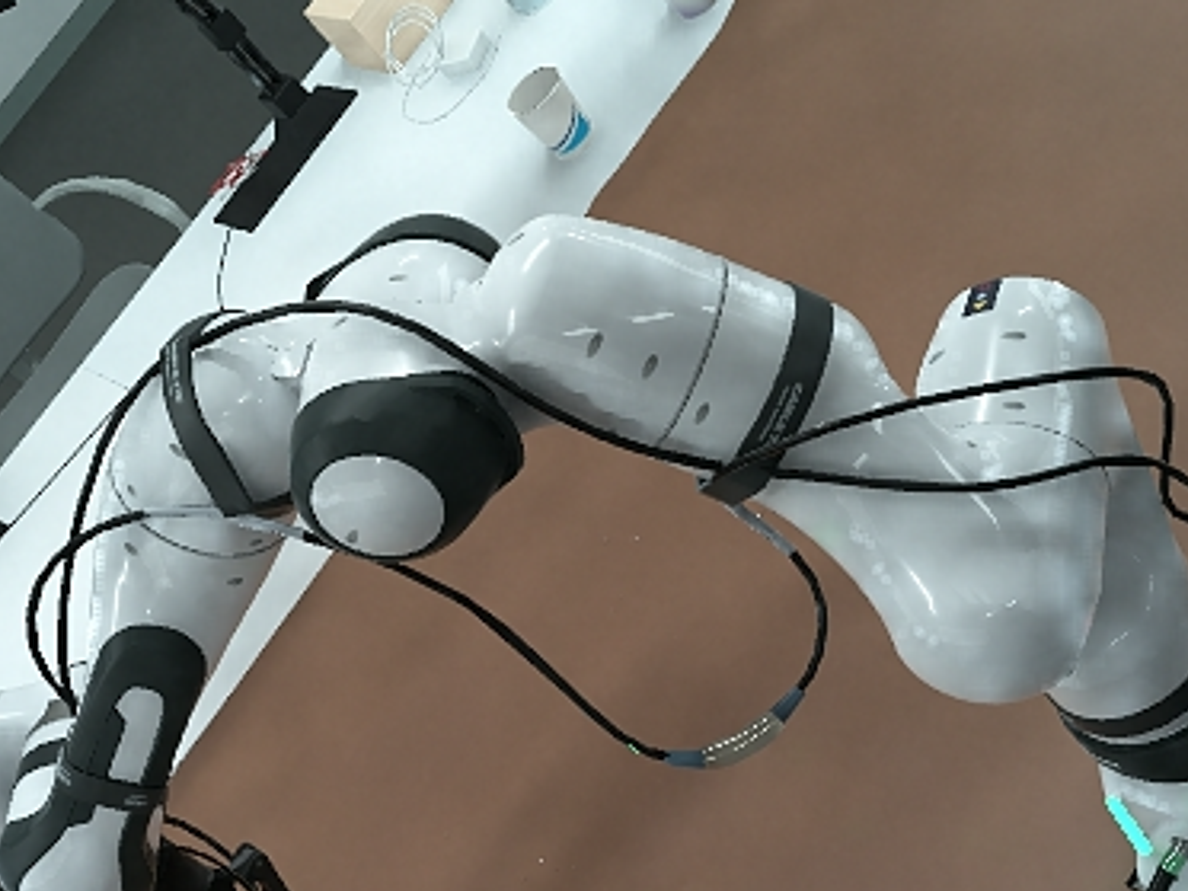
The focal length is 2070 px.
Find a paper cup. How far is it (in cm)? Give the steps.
Location: (541, 116)
Edges: (522, 80), (588, 146)
Apparent size = √((588 − 522)² + (146 − 80)²) = 93 px
Actual size ≈ 10.2 cm
Distance from the camera = focal length × actual size ÷ apparent size = 2070 × 10.2 ÷ 93 = 227.0 cm
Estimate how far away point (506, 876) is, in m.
1.707
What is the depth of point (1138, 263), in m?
1.661
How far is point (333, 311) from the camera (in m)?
1.061
